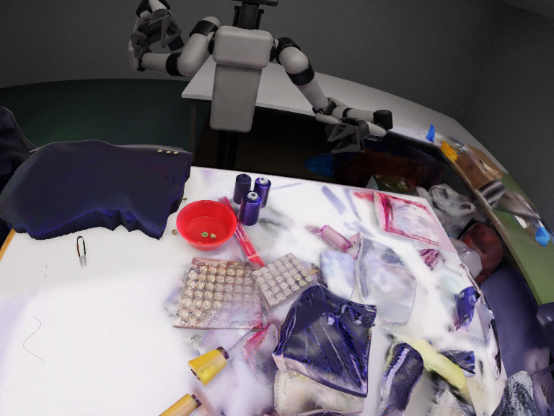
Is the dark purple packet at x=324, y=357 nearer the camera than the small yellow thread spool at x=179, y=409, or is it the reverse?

the small yellow thread spool

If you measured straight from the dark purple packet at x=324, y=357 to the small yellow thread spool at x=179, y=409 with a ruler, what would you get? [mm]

294 mm

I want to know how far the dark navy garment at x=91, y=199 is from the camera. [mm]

583 mm

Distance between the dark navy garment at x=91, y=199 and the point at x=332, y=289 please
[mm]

668 mm

